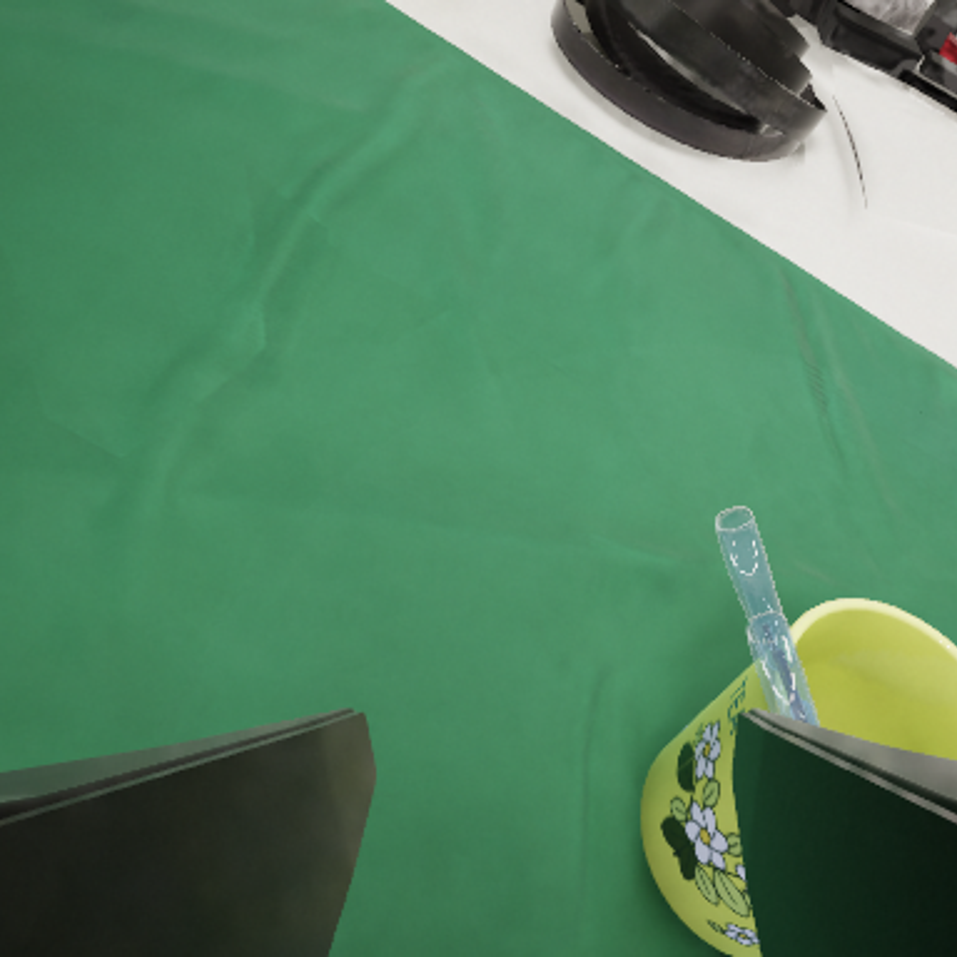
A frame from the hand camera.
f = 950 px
distance from camera to the surface at (48, 330) (centimetres): 35.5
fingertips to the surface at (16, 714) along approach axis (centimetres): 11.2
the surface at (16, 714) lateral position vs fingertips (centimetres): left by 16.1
